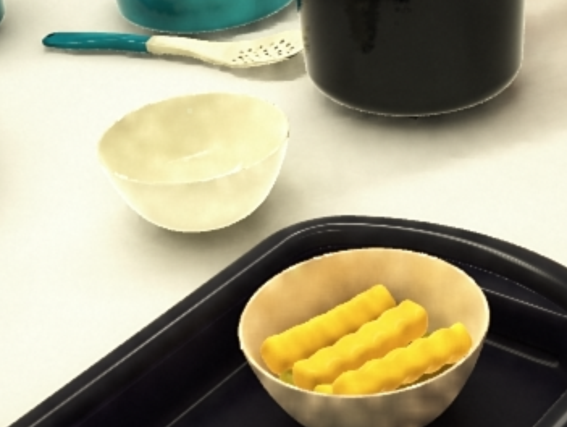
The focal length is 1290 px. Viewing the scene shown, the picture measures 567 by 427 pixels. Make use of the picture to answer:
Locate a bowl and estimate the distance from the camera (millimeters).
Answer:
(225, 146), 587 millimeters

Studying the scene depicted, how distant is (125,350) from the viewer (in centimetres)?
43.9

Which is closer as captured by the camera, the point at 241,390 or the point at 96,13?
the point at 241,390

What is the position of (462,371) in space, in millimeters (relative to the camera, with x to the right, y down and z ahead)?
(56, 49, 399)

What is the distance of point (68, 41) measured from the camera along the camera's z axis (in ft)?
2.409

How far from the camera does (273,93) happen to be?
0.664 meters

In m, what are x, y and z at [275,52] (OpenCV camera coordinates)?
(-0.004, -0.086, 0.695)

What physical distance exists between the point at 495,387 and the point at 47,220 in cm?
23.2

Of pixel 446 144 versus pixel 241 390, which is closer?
pixel 241 390

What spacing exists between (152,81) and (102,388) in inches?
11.58

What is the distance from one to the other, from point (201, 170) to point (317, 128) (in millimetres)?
70

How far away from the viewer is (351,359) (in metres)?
0.416

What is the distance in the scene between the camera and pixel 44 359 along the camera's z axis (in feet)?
1.609

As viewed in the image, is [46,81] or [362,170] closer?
[362,170]

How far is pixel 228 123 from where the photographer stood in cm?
58.5

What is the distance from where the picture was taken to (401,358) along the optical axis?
0.403 metres

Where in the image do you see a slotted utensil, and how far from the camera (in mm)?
(241, 52), 707 mm

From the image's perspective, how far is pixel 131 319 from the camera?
1.662ft

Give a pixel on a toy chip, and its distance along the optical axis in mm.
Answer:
(380, 377), 396 mm

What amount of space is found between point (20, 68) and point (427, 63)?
0.250 metres
